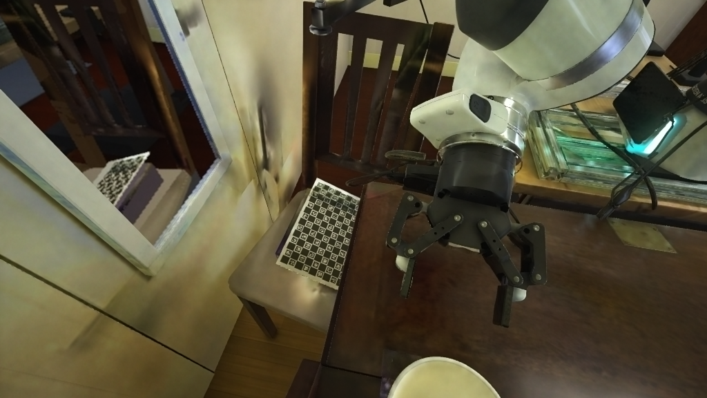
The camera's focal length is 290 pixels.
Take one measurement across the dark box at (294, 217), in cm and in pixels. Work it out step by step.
Actual span ~ 21.7 cm
Edge pixels: (276, 257), (309, 188)
Span in the image = sqrt((309 - 276)**2 + (257 - 188)**2) = 76 px
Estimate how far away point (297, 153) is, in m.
1.521
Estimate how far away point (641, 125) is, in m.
0.574
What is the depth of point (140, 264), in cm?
57.7
